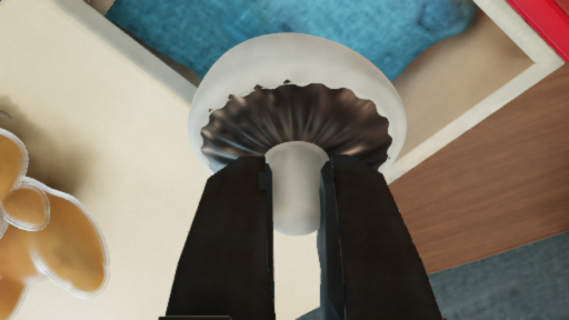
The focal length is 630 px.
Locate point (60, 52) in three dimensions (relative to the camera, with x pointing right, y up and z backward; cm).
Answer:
(-6.0, 2.9, -17.1)

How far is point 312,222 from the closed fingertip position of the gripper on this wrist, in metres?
0.009

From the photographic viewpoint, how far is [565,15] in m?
0.17

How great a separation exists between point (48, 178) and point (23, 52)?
4.8 cm

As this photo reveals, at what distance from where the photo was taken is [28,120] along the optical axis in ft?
0.62

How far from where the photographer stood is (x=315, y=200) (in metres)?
0.12

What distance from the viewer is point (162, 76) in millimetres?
177

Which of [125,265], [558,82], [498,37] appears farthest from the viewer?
[558,82]

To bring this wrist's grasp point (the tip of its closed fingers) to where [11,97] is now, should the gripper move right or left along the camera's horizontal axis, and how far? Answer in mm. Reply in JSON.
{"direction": "left", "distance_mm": 81}

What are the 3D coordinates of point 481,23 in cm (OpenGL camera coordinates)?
(6.7, 4.6, -21.5)

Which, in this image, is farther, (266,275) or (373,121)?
(373,121)

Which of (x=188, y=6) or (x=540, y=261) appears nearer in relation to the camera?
(x=188, y=6)

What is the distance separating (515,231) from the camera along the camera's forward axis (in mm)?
356

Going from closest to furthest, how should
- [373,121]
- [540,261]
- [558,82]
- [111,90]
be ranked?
[373,121], [111,90], [558,82], [540,261]

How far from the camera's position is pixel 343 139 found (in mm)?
126

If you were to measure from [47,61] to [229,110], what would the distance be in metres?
0.07

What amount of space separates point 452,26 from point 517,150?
12.4 cm

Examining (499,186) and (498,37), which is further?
(499,186)

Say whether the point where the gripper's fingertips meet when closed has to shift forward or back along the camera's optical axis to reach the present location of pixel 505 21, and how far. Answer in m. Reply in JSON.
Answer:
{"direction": "forward", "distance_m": 0.046}

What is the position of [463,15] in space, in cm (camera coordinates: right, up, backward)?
(6.0, 4.9, -21.3)

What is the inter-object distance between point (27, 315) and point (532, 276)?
261 millimetres

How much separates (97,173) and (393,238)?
126 mm

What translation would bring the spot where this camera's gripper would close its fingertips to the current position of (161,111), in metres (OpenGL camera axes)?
(-0.038, 0.020, -0.055)

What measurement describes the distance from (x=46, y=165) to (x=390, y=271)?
13.9 cm

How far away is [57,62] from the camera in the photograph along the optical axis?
0.17 m

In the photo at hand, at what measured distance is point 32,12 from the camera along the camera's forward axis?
16.3cm

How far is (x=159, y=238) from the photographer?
8.70 inches
